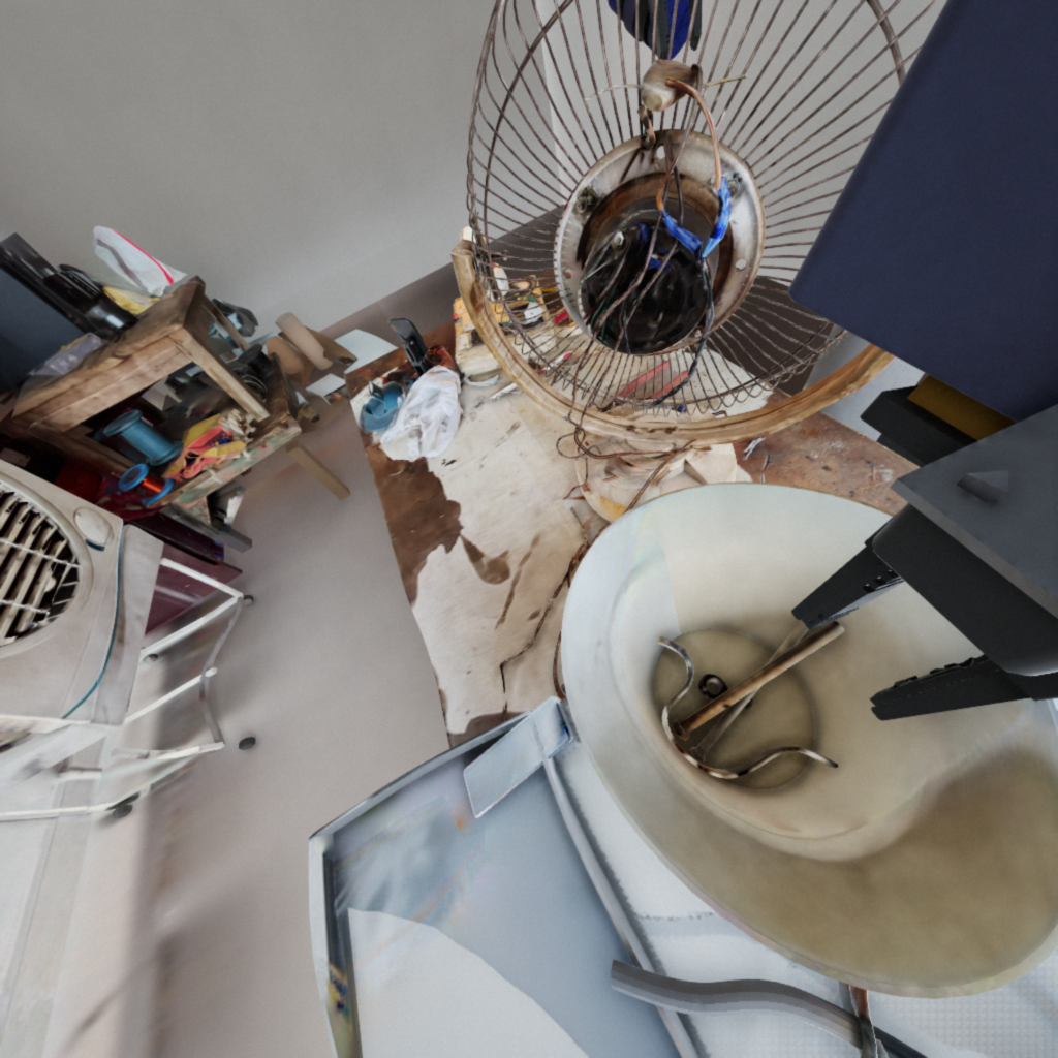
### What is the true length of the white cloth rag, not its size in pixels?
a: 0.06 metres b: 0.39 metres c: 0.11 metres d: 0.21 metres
d

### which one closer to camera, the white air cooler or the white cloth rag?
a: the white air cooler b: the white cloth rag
b

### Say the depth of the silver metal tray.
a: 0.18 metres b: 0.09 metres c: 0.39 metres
a

